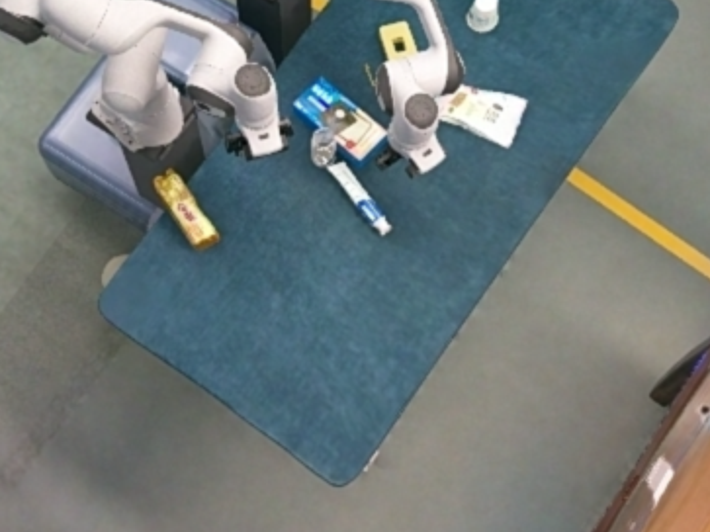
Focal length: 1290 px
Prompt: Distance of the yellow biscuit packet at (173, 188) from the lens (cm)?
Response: 296

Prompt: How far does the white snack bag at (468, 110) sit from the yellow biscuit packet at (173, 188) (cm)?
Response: 72

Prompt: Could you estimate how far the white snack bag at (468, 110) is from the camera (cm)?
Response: 305

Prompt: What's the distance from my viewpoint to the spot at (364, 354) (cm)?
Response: 291

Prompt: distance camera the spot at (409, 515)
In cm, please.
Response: 354

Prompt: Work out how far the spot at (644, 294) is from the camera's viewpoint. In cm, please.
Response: 375

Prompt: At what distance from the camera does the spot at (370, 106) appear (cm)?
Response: 309

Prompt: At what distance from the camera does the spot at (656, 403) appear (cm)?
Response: 365

